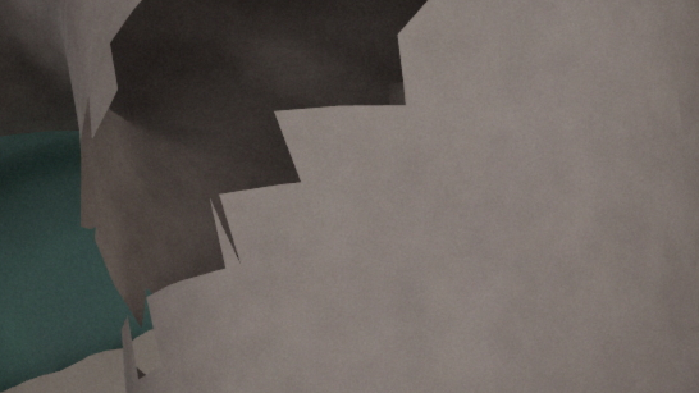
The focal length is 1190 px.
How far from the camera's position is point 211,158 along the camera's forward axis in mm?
144

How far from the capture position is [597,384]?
0.10 m

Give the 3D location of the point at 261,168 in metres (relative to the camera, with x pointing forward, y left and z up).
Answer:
(0.148, 0.011, 0.003)

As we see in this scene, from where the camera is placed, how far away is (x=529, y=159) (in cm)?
9.2

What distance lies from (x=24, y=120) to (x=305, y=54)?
0.07 metres

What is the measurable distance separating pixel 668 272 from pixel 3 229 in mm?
342

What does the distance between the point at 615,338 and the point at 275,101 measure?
0.334ft

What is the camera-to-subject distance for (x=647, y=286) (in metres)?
0.10

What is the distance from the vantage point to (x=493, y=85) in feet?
0.30

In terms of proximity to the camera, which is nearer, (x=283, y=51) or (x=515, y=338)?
(x=515, y=338)

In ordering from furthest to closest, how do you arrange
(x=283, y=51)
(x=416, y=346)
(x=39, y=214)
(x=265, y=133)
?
(x=39, y=214), (x=283, y=51), (x=265, y=133), (x=416, y=346)

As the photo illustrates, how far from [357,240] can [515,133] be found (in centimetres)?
1.5

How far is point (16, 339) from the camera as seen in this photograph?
0.37m

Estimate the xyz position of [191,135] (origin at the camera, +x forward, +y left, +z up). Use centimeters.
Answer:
(16.6, 2.2, 0.9)

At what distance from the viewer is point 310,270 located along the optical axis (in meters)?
0.09

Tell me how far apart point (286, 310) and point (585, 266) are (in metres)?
0.02

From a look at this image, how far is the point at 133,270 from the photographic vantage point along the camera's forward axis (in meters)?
0.11

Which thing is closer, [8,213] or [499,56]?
[499,56]

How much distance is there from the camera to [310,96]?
0.19 metres

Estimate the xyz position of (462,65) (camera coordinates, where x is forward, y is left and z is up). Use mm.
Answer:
(92, -9, 10)

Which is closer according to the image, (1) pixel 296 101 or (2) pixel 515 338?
(2) pixel 515 338

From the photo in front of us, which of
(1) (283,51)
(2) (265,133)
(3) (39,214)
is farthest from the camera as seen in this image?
(3) (39,214)
